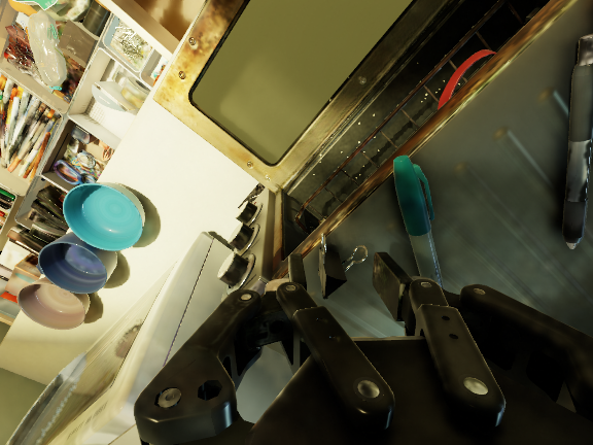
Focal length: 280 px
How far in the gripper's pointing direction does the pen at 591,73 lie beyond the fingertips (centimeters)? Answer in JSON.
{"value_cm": 1.0}

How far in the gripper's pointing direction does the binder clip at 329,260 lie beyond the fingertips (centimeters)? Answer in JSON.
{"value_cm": 3.4}

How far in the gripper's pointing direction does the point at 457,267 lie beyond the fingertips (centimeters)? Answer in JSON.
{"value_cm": 5.0}

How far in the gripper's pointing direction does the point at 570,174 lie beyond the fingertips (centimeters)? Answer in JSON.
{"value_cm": 2.5}

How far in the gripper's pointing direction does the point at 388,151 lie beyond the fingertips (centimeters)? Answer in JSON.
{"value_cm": 21.8}

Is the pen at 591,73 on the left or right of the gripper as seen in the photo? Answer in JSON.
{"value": "right"}

